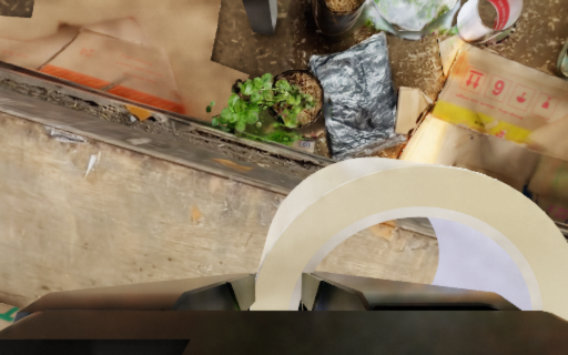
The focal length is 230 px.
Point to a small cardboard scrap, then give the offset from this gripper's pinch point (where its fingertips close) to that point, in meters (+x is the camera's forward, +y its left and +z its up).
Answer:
(411, 112), offset (0.358, -0.256, 0.180)

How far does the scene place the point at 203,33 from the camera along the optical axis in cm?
44.8

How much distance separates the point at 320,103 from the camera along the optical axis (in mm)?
375

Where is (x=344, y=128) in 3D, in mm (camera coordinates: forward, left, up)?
(467, -123, 100)

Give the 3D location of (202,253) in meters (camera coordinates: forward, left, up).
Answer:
(0.219, 0.078, -0.072)

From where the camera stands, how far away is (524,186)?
490 mm

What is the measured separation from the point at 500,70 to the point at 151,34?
664 mm

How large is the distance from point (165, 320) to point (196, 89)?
46.2cm

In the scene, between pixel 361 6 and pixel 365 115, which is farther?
pixel 365 115

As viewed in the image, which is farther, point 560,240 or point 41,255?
point 41,255

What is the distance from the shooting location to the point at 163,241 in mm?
217

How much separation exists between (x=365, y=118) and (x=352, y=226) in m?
0.432

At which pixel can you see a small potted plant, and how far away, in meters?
(293, 105), 0.374 meters

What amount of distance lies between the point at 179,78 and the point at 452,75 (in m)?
0.516

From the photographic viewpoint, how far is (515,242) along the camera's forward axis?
0.071m

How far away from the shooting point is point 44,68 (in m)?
0.379

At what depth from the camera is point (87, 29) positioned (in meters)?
0.427

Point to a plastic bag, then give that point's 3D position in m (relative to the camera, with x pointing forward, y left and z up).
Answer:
[348,132], at (0.471, -0.133, 0.092)

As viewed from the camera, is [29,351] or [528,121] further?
[528,121]

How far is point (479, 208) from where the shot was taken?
70 millimetres
